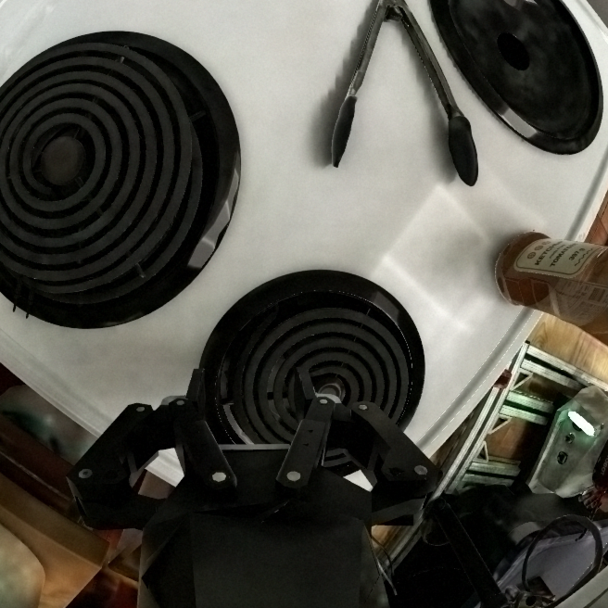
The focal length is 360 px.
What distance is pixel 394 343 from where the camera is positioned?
0.28 m

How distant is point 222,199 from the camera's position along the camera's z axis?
24.5cm

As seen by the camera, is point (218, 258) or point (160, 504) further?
point (218, 258)

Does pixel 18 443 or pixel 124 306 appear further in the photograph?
pixel 18 443

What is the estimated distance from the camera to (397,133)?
0.26 meters

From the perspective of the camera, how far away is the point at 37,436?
496 mm

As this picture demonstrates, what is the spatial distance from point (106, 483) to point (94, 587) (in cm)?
71.2

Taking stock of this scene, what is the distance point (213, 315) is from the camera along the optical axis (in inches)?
10.42

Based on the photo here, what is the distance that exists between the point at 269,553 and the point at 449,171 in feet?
0.97

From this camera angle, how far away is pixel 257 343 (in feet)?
0.98

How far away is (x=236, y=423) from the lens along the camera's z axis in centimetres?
29.1

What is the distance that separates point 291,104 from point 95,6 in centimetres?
19.1

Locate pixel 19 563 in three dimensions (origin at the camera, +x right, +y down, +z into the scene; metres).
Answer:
(-0.311, 0.301, 0.243)

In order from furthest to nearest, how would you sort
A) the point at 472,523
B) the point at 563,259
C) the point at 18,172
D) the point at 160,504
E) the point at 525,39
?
1. the point at 472,523
2. the point at 525,39
3. the point at 563,259
4. the point at 18,172
5. the point at 160,504

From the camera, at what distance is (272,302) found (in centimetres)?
26.4

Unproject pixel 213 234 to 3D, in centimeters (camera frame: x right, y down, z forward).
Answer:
(-6.3, -5.0, 24.9)

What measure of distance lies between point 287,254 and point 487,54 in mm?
309
